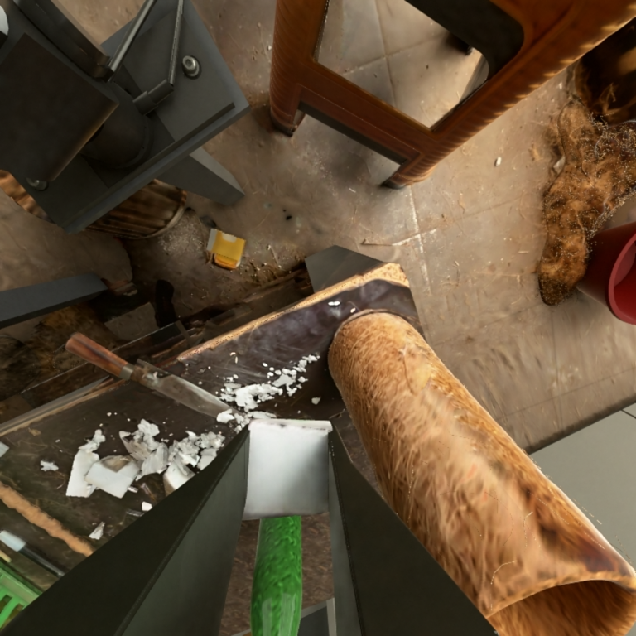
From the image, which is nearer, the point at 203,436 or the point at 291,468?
the point at 291,468

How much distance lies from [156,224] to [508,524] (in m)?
0.77

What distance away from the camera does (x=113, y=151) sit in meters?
0.21

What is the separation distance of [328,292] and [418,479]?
212mm

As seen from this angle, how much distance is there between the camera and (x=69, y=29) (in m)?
0.13

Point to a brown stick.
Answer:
[87,549]

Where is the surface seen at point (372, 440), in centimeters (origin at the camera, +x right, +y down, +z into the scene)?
(3.7, 8.4, 18.0)

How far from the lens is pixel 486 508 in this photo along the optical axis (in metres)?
0.11

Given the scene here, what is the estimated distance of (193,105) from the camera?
0.23 metres

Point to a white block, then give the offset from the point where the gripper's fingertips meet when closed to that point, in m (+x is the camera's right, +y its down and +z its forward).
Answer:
[291,486], offset (0.001, 0.006, -0.011)

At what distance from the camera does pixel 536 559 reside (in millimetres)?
91

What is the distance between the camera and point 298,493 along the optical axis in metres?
0.10

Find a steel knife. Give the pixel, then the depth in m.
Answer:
(190, 393), 0.334 m

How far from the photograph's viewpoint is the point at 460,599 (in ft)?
0.14

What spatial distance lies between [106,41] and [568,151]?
985 millimetres

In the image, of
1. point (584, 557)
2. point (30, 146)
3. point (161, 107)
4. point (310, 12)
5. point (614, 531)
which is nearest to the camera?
point (584, 557)

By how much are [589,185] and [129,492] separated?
3.911ft

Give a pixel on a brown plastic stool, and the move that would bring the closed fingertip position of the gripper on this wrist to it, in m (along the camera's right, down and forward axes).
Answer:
[575, 25], offset (0.231, -0.308, 0.113)

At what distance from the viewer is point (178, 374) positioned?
1.073 feet

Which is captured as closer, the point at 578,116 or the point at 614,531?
the point at 578,116

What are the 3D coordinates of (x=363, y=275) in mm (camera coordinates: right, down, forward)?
(54, -50, 306)
